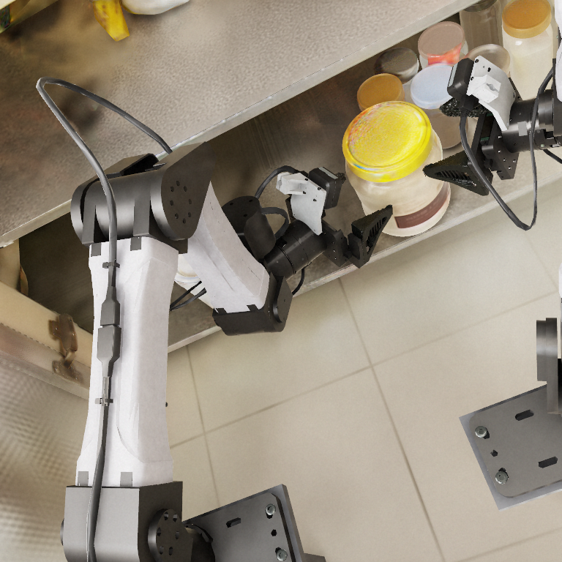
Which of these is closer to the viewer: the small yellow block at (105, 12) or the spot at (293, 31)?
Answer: spot at (293, 31)
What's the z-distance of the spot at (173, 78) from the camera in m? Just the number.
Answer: 0.799
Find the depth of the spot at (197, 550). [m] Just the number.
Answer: 0.533
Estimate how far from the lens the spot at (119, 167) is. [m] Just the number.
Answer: 0.576
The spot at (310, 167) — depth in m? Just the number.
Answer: 1.046
